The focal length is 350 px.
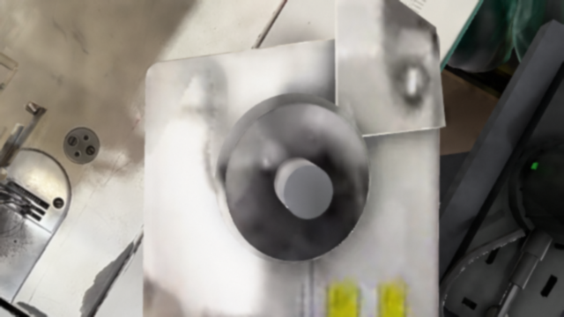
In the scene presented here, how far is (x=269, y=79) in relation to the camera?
75mm

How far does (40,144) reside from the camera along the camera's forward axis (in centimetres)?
24.7

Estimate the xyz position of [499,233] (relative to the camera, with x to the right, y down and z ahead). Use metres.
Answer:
(0.137, 0.048, 0.224)

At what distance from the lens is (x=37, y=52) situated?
0.25 m

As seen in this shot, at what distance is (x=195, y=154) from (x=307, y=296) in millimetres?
38

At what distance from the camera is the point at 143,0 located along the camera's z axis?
0.827ft

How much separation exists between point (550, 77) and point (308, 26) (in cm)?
16.7

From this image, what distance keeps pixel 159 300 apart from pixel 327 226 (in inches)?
1.69

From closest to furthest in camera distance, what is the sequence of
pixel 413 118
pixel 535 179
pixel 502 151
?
pixel 413 118 < pixel 535 179 < pixel 502 151

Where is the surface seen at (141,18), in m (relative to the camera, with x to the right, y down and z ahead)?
(-0.100, -0.100, 0.251)

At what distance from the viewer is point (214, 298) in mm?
75

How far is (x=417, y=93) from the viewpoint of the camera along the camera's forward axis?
2.70 inches

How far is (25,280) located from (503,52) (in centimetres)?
44.7

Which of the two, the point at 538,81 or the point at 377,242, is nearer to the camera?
the point at 377,242

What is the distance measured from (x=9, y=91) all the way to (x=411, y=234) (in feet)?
0.94

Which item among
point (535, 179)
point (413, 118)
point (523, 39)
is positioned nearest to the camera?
point (413, 118)

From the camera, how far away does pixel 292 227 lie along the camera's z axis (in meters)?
0.06

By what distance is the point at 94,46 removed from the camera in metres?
0.25

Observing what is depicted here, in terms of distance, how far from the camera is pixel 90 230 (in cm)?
24.4

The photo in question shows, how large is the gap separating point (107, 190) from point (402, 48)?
0.761ft

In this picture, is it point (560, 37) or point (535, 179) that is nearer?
point (535, 179)

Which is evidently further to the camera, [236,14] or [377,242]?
[236,14]

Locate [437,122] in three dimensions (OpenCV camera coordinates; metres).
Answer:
(0.030, -0.007, 0.068)
